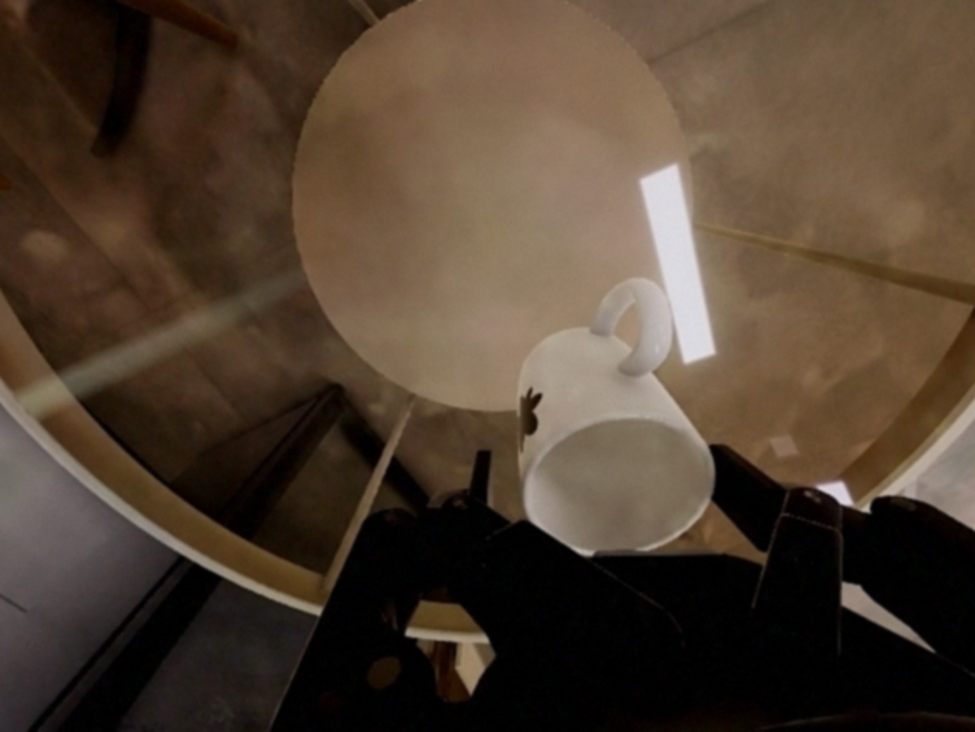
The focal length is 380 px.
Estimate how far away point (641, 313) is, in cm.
13.2
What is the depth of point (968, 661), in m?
0.080
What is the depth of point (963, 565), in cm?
8.0
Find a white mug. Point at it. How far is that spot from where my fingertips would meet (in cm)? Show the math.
Where the fingertips would meet: at (592, 455), depth ~ 16.5 cm
White mug: at (584, 477), depth ~ 19.0 cm
Forward = object depth - fingertip depth = 19.0 - 16.5 = 2.5 cm
Right of the fingertips ~ 0.2 cm
Down from the fingertips ~ 1.8 cm
Total distance = sqrt(forward**2 + right**2 + down**2) = sqrt(2.5**2 + 0.2**2 + 1.8**2) = 3.1 cm
